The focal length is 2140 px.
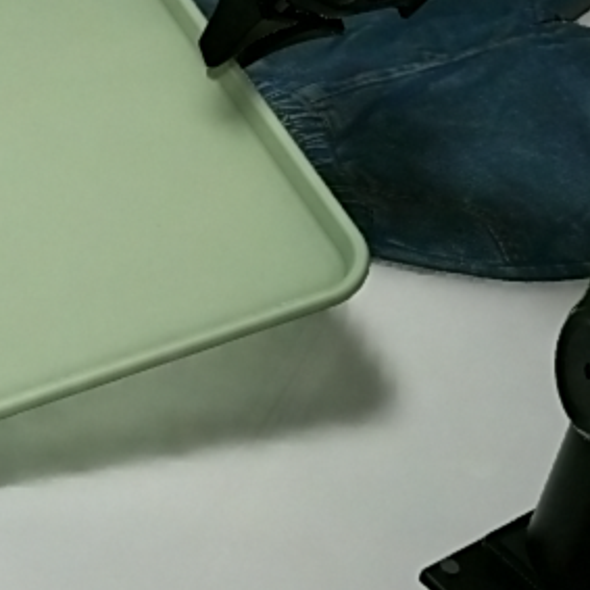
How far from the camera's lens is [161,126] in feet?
3.810

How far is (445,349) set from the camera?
1.199 meters

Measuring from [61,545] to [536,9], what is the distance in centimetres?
65.3

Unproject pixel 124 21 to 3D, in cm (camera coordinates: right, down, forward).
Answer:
(-9.8, -15.7, 121.7)

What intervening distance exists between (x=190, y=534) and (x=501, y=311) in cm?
28.2

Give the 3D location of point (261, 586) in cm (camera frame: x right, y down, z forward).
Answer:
(-1.6, 13.8, 102.5)

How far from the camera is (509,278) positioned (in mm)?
1258

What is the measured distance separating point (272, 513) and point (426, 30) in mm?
494

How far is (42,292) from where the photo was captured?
1074 millimetres

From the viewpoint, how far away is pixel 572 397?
91.7cm

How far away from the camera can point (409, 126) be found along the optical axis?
4.447 feet

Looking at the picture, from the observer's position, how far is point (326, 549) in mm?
1055

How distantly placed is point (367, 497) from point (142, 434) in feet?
0.387

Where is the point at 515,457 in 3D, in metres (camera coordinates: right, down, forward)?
(0.116, 0.085, 1.143)

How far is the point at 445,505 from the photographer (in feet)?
3.611

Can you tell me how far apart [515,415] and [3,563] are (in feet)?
1.033

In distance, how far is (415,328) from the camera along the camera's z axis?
120.7 centimetres
